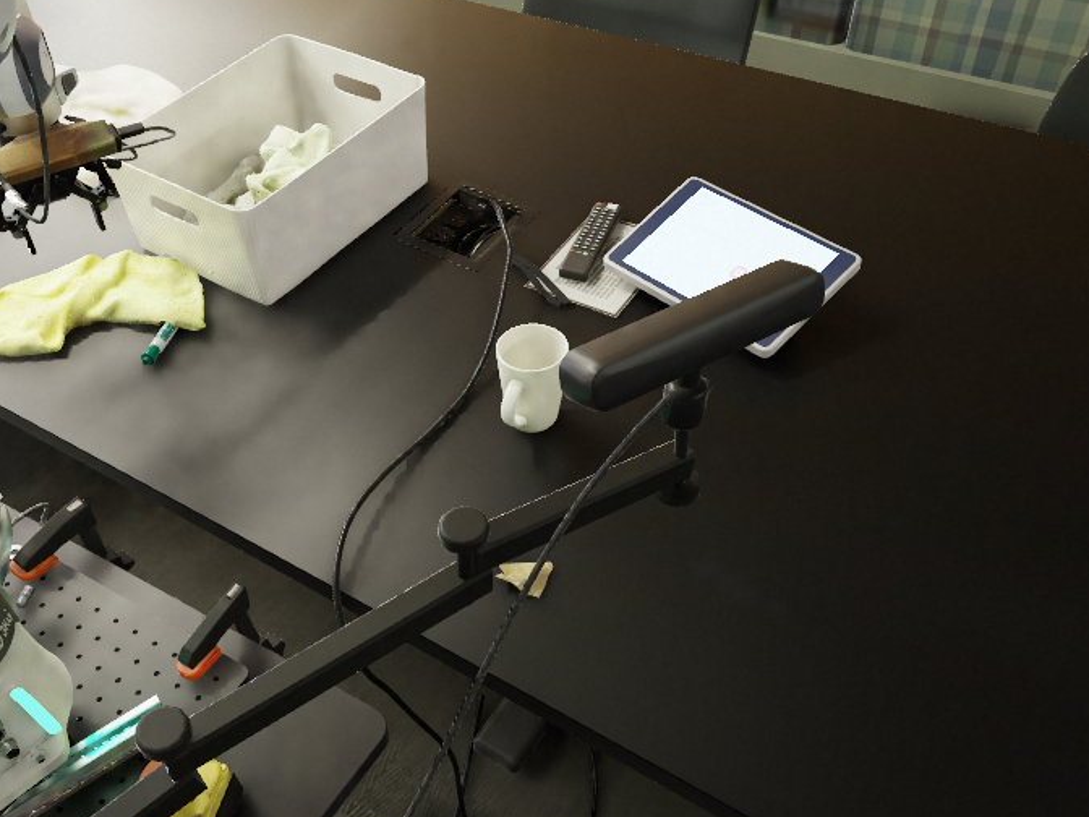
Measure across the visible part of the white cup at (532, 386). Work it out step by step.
True size ≈ 12.6 cm
Edge pixels: (532, 324), (532, 432)
Apparent size = 432 - 324 = 108 px
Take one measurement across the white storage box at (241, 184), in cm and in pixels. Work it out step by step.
True size ≈ 43.3 cm
Edge pixels: (154, 252), (391, 68)
Apparent size = √((391 - 154)² + (252 - 68)²) = 300 px
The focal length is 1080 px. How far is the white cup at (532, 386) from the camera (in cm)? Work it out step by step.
Distance = focal length · true size / apparent size = 1080 · 12.6 / 108 = 126.0 cm
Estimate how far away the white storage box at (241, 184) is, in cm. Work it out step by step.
Distance = focal length · true size / apparent size = 1080 · 43.3 / 300 = 155.9 cm
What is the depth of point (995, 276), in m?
1.40
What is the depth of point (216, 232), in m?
1.42
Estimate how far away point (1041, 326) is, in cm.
133.5
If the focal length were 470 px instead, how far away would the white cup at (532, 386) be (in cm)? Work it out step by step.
Distance = focal length · true size / apparent size = 470 · 12.6 / 108 = 54.8 cm
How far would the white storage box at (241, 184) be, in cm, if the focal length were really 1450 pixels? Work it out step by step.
Distance = focal length · true size / apparent size = 1450 · 43.3 / 300 = 209.3 cm
